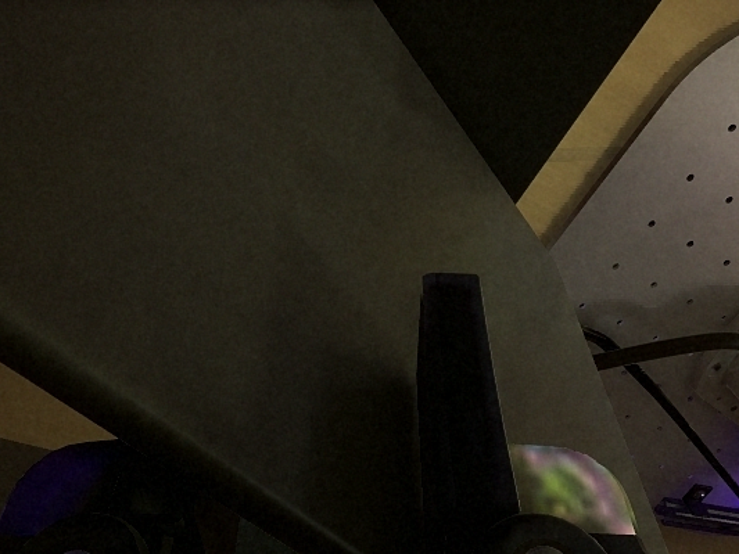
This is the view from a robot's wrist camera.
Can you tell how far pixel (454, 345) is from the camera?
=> ~3 inches.
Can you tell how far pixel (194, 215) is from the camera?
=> ~3 inches.
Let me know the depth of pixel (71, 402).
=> ~2 inches.
